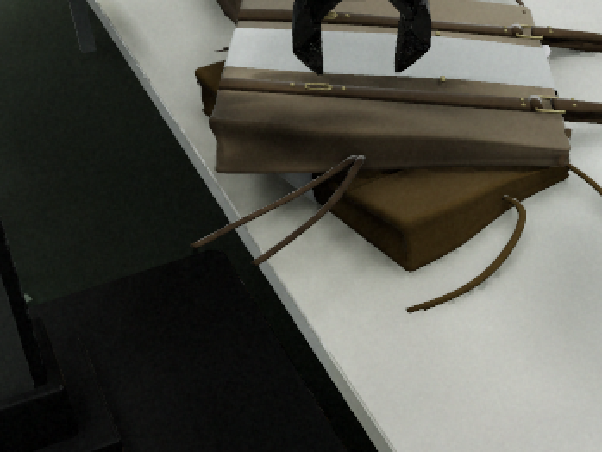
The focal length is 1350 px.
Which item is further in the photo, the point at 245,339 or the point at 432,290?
the point at 245,339

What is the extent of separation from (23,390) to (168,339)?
0.29 meters

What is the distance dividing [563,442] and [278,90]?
498 millimetres

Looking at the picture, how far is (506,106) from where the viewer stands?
4.380ft

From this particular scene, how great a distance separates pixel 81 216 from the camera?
9.307 ft

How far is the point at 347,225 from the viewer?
1.28 meters

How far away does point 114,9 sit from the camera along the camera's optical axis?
184.3 centimetres

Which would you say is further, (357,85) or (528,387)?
(357,85)

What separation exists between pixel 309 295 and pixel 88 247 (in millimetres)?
1592

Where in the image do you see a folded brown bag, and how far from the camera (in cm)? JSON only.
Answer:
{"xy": [506, 118], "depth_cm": 131.5}

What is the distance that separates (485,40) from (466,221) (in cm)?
34.4

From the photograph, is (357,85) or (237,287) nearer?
(357,85)

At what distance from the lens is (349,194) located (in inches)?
49.32

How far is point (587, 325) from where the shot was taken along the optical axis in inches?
43.49

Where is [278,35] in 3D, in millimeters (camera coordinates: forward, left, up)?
(1474, 25, 209)

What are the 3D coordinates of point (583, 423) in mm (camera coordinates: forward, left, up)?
(1007, -209, -145)

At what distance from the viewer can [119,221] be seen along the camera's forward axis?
2.80m

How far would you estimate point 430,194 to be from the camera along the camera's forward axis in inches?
48.13
